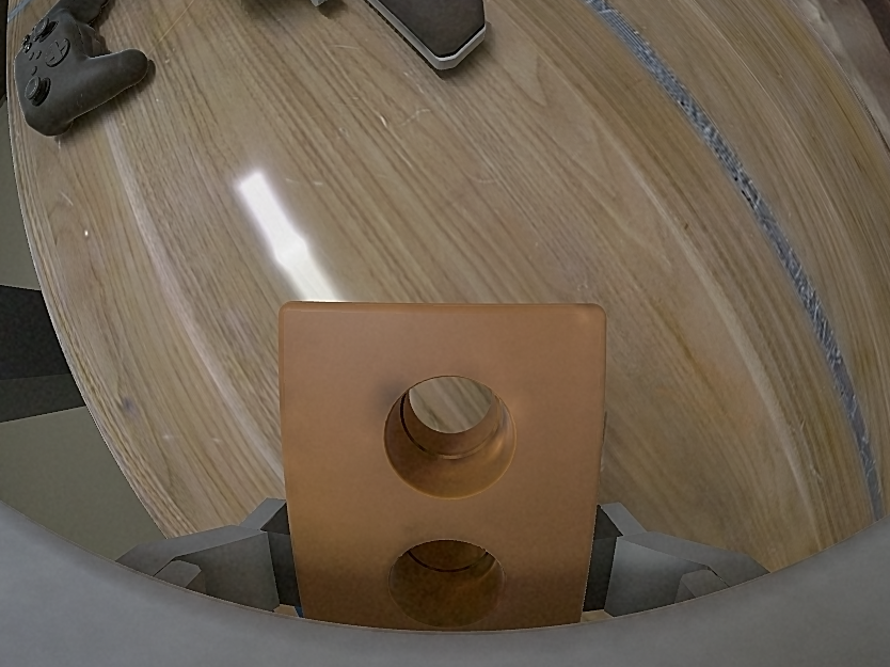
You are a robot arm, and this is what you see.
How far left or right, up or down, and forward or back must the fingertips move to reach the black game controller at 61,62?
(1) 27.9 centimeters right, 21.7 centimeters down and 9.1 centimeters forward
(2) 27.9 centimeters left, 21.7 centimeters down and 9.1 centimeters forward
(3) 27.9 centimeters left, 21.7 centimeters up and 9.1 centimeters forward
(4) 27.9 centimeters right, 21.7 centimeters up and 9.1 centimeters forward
(3)
